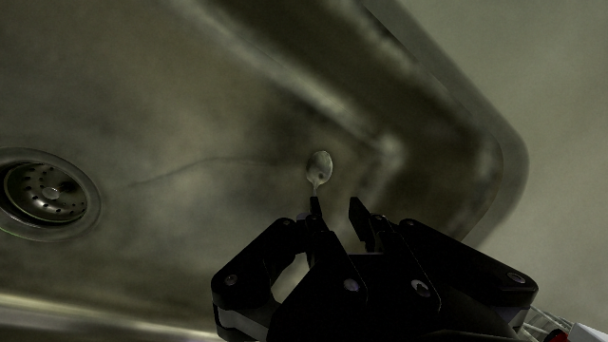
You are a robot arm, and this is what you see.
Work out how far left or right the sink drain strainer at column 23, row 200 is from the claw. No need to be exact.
Left 37 cm
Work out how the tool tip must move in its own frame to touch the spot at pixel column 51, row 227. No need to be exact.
Left 34 cm, down 5 cm and forward 5 cm
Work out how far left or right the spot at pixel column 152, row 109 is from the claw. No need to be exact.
Left 19 cm
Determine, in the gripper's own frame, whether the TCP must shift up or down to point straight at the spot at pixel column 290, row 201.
Down
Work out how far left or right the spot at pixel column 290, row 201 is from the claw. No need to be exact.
Left 5 cm
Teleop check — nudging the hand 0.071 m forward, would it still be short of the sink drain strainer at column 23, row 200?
No
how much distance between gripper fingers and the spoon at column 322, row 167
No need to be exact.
9 cm
